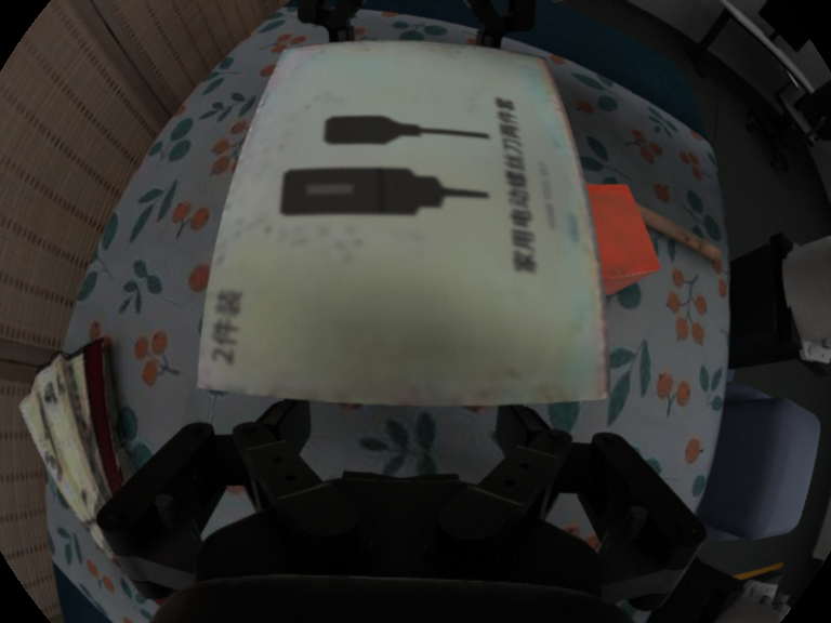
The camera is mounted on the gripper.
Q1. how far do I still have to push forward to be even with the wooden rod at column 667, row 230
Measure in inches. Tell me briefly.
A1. Approx. 4.7 inches.

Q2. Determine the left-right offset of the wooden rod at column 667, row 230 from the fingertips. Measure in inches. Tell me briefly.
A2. My estimate is 10.2 inches to the right.

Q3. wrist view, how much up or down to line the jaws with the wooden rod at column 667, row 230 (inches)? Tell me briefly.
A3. 4.5 inches up relative to the gripper axis.

